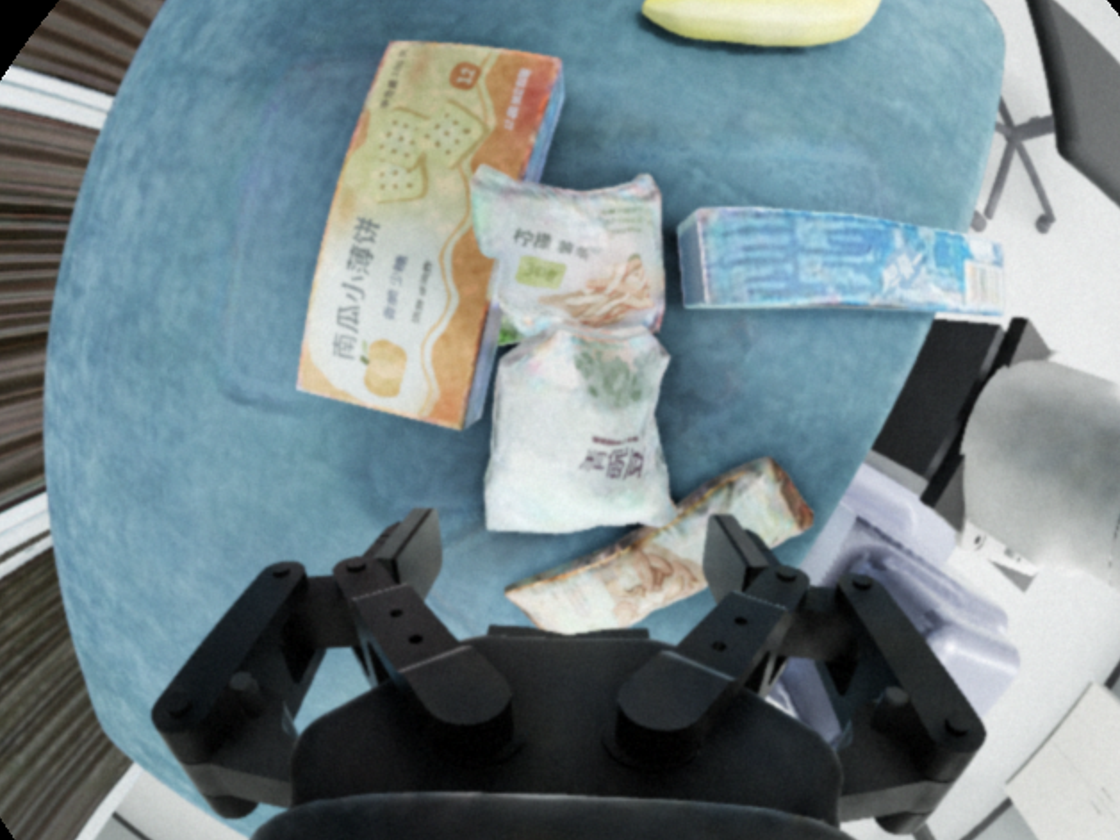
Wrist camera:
the yellow banana at (708, 15)-the office chair at (978, 220) closer to camera = the yellow banana
the orange biscuit box at (434, 320) camera distance = 214 millimetres
the white snack bag at (605, 432) width = 89 millimetres
